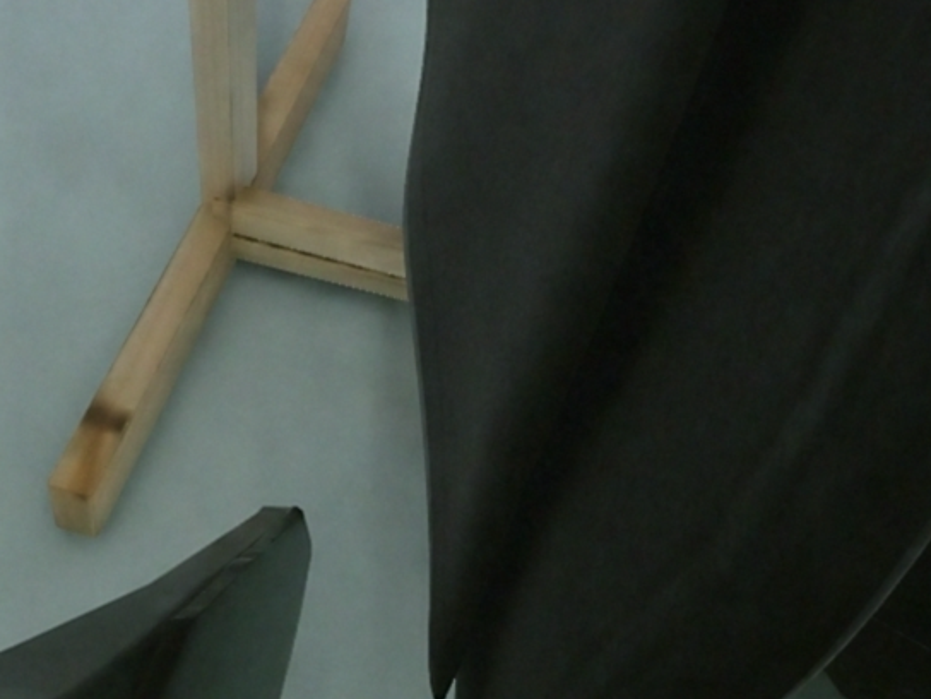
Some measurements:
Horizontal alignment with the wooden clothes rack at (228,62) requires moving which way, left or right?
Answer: left
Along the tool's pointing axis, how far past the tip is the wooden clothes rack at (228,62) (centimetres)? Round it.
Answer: 20 centimetres
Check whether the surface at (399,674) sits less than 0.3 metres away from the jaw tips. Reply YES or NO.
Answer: YES
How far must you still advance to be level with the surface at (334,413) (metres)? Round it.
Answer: 0.15 metres
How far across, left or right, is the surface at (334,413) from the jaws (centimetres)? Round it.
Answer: left 7 centimetres
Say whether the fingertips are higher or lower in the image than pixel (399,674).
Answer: higher
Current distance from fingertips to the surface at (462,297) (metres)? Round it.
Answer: 0.03 metres
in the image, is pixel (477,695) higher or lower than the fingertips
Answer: lower
